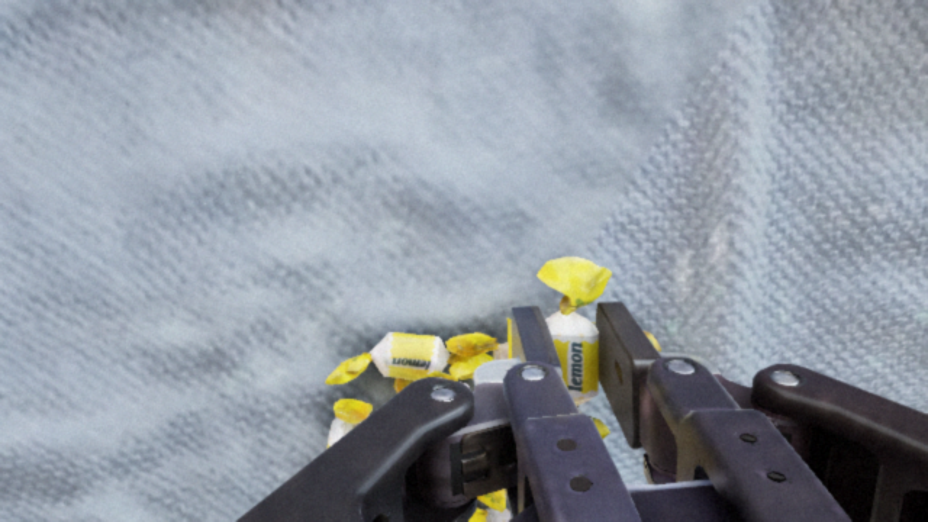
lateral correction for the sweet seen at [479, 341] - left
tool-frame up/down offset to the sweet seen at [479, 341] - 0.7 in down
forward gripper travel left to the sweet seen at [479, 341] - 1.4 in
